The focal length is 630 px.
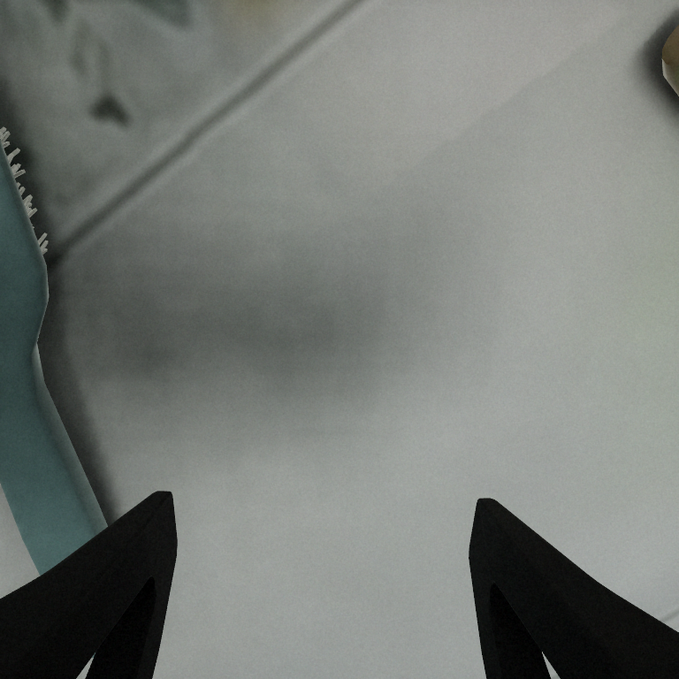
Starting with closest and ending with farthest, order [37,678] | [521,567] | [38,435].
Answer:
1. [37,678]
2. [521,567]
3. [38,435]

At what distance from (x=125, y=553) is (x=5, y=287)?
7.8 cm

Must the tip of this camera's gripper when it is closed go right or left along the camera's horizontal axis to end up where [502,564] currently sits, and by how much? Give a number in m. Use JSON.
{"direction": "right", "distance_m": 0.028}

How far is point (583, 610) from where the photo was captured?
0.074 metres

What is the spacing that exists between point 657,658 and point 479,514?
0.048 m

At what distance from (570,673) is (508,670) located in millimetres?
26

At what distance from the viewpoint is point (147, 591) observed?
0.102 metres

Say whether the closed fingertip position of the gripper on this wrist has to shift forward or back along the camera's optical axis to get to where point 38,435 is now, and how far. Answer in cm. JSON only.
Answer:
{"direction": "forward", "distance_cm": 4.1}

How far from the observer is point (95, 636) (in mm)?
78

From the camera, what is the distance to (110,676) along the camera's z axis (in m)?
0.094

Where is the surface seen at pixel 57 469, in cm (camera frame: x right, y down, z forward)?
(-7.3, 3.3, 16.3)

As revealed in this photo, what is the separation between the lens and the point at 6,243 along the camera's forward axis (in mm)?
132

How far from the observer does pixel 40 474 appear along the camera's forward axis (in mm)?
162

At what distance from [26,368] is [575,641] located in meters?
0.129

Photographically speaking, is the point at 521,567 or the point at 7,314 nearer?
the point at 521,567

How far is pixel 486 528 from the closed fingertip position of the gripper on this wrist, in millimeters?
29

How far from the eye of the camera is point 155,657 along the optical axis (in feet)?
0.340

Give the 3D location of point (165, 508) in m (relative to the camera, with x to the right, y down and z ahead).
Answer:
(-0.030, 0.029, 0.107)

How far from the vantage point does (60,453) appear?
0.532 feet

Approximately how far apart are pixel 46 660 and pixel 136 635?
0.115 feet

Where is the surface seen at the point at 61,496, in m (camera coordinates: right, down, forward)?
(-0.074, 0.042, 0.167)

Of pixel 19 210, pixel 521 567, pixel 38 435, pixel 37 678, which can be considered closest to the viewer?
pixel 37 678

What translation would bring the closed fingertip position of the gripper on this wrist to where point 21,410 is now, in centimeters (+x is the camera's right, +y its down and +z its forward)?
(-7.4, -1.6, 3.6)

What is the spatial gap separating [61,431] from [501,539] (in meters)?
0.119

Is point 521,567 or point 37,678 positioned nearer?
point 37,678

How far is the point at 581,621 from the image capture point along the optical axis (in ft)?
0.233

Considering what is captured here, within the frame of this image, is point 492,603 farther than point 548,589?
Yes
